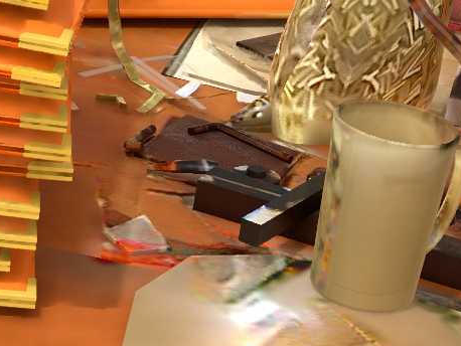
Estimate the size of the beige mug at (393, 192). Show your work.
Actual size: about 11.9 cm
Endpoints: (376, 312), (406, 104)
Size in the image = sqrt((406 - 376)^2 + (312 - 104)^2) = 210 px
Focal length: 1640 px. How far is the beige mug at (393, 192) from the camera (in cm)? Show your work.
Distance from the camera = focal length * actual size / size in the image = 1640 * 11.9 / 210 = 92.9 cm
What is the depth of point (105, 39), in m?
1.282
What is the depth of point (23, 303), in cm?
83.0
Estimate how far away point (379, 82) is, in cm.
113.9
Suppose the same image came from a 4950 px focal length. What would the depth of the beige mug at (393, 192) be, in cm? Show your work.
Distance from the camera = focal length * actual size / size in the image = 4950 * 11.9 / 210 = 280.5 cm
